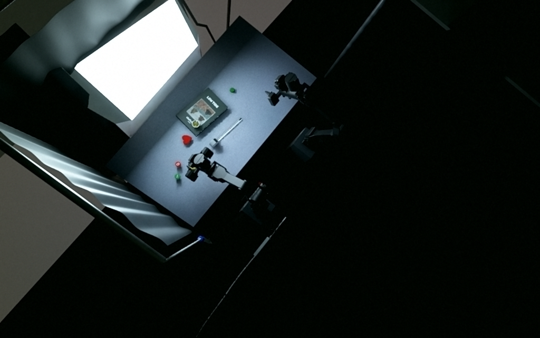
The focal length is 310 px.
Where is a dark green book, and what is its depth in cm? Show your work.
Location: (207, 102)
Edges: (185, 126), (218, 97)
Size in pixels = √((218 - 185)² + (126 - 97)²) = 44 px
True size ≈ 25.2 cm
Distance from the camera = focal length · true size / size in pixels = 310 · 25.2 / 44 = 177.5 cm
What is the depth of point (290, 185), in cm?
258.1
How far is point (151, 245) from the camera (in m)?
2.320
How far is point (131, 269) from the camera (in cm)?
226.8
